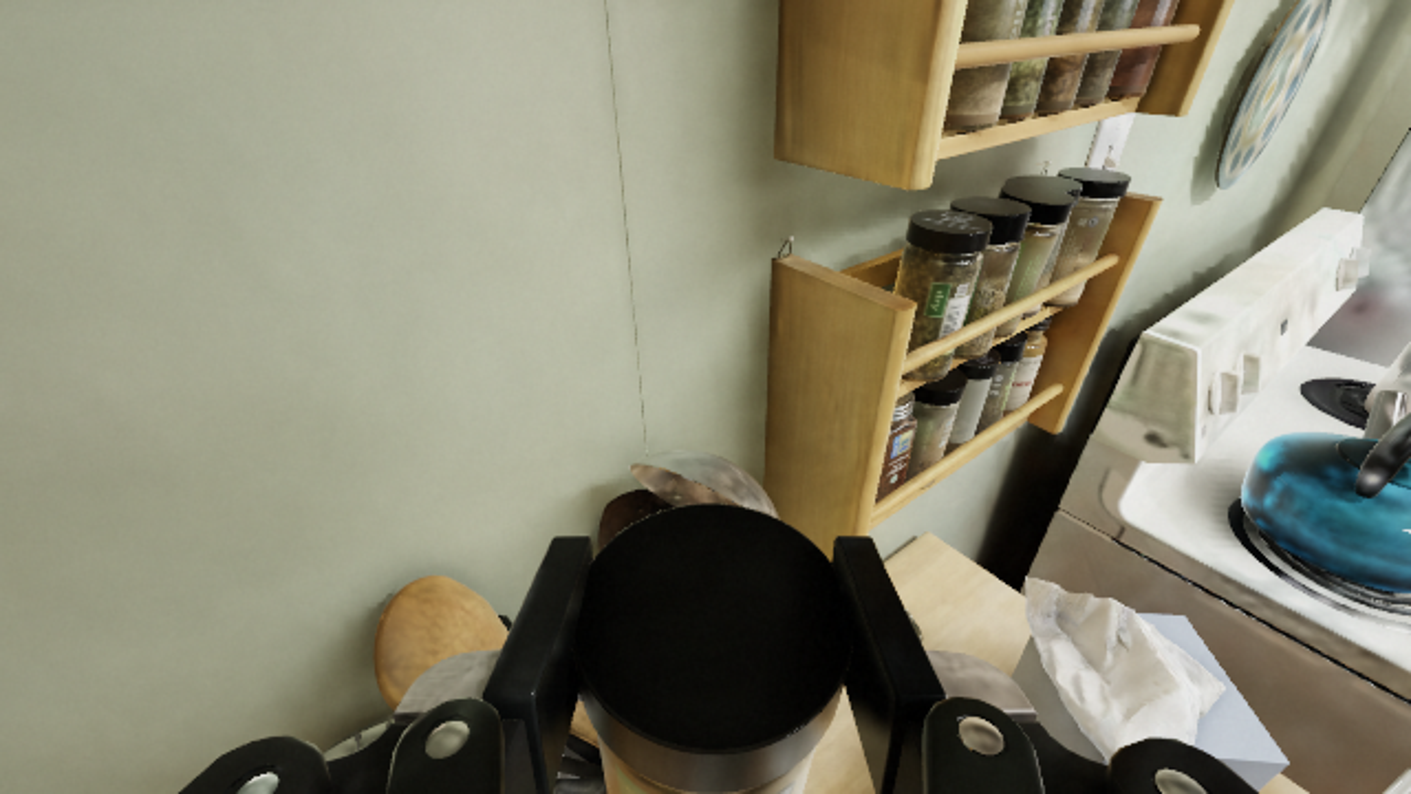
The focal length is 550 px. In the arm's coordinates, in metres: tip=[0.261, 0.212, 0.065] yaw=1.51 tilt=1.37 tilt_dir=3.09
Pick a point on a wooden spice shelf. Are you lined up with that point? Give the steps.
Wooden spice shelf: at (819, 433)
Going straight down, the gripper lands at: (718, 784)
Error right in the image ≈ 0.072 m
Error up in the image ≈ 0.222 m
Image right, in the arm's axes = (cos(yaw), sin(yaw)) = (cos(1.51), sin(1.51)) = (0.061, 0.998)
Image up, in the arm's axes = (-sin(yaw), cos(yaw)) = (-0.998, 0.061)
Move = error right × image right + error up × image up = 0.072 × (0.061, 0.998) + 0.222 × (-0.998, 0.061) = (-0.217, 0.085) m
Target = tip + move = (0.261, 0.212) + (-0.217, 0.085) = (0.044, 0.297) m
Length of the move = √((-0.217)² + 0.085²) = 0.233 m
Lined up (within 0.02 m)? 0.233 ≥ 0.02, so no
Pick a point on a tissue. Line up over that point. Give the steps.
Tissue: at (1136, 667)
Going straight down, the gripper lands at: (718, 784)
Error right in the image ≈ 0.298 m
Error up in the image ≈ 0.149 m
Image right, in the arm's axes = (cos(yaw), sin(yaw)) = (cos(1.51), sin(1.51)) = (0.061, 0.998)
Image up, in the arm's axes = (-sin(yaw), cos(yaw)) = (-0.998, 0.061)
Move = error right × image right + error up × image up = 0.298 × (0.061, 0.998) + 0.149 × (-0.998, 0.061) = (-0.131, 0.306) m
Target = tip + move = (0.261, 0.212) + (-0.131, 0.306) = (0.130, 0.518) m
Length of the move = √((-0.131)² + 0.306²) = 0.333 m
Lined up already (within 0.02 m)? 0.333 ≥ 0.02, so no
